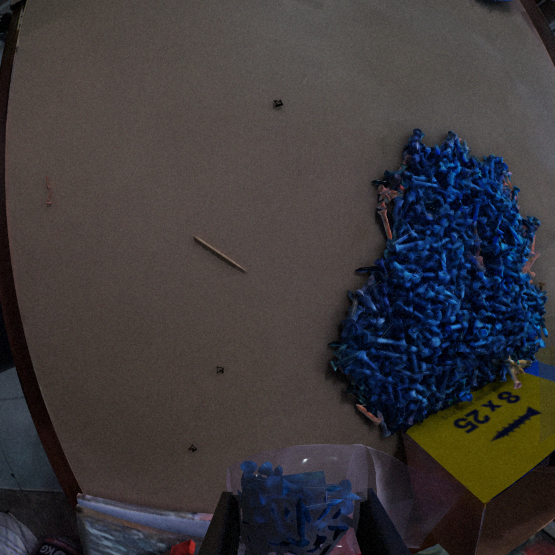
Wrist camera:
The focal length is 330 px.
Find the distance between the spot at pixel [442, 234] and the camera. Answer in m. 0.226 m
What's the camera depth reading for the spot at pixel [450, 433] in m? 0.198 m
0.39 m — is the spot at pixel [193, 402] closer than that to the camera? yes
The spot at pixel [193, 402] is how far from the spot at pixel [162, 120] in m? 0.202 m
distance from camera to the spot at pixel [167, 84] in m? 0.213 m
Tell me the distance from the viewpoint to the spot at pixel [453, 302]. Answer in m. 0.205 m
